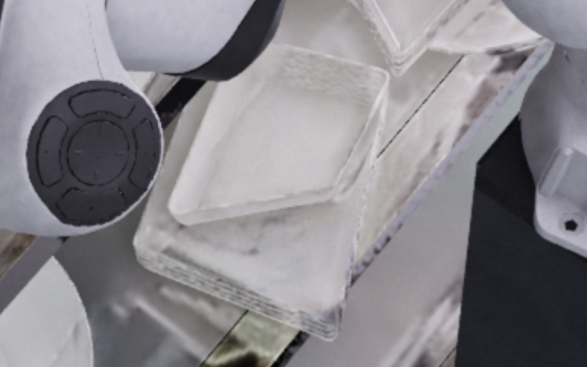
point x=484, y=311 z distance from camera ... 1.6 m.
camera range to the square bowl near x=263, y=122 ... 1.8 m.
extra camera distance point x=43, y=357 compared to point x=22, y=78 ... 0.7 m.
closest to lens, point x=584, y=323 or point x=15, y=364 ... Point x=584, y=323.
